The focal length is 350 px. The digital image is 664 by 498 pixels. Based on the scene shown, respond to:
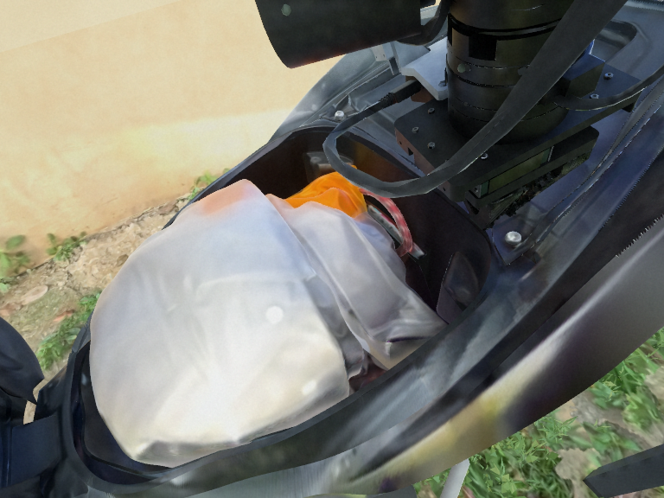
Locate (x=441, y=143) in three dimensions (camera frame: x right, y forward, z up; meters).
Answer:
(0.058, 0.193, 0.057)

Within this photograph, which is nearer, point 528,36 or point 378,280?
point 528,36

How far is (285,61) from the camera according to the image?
15.2 centimetres

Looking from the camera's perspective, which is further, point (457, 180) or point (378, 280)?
point (378, 280)

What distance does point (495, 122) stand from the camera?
0.263 feet

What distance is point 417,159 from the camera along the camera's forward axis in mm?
208

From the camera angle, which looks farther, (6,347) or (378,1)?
(6,347)

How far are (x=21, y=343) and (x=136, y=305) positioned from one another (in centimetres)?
17.5

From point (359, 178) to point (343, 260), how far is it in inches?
6.72

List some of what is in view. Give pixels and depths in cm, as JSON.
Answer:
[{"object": "white bag", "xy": [242, 314], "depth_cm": 26.5}]

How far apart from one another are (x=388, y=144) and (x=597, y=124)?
7.25 inches

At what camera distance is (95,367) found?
0.874 ft

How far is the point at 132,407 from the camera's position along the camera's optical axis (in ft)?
0.829

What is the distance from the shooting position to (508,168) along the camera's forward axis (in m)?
0.179

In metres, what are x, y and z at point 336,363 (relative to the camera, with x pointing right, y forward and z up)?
(0.003, 0.273, -0.088)

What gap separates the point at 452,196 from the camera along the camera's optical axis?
0.185m

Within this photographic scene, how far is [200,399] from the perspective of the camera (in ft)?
0.820

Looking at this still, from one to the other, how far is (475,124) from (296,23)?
9.8cm
